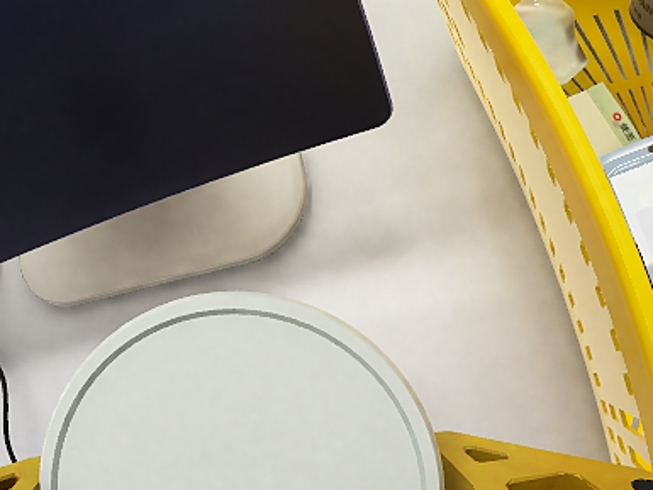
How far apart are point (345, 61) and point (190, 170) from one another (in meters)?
0.099

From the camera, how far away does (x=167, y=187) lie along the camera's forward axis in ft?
1.017

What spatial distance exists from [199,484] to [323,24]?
226mm

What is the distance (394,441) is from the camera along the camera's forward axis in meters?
0.070

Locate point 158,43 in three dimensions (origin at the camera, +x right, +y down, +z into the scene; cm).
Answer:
(-7.0, -9.1, 24.6)

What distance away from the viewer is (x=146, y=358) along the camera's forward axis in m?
0.073

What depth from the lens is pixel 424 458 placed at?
0.068 m

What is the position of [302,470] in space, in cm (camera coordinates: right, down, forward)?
(-0.2, 2.7, 6.9)

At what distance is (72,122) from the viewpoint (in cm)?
26.7

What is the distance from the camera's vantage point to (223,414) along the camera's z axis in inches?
2.79

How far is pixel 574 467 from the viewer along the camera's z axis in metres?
0.072

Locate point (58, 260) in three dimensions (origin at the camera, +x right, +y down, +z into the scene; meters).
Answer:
(-0.209, 0.009, 0.432)

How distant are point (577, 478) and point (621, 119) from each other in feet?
1.243

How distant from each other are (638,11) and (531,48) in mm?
300

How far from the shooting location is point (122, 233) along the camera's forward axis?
426 mm

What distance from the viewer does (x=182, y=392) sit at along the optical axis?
0.072 meters
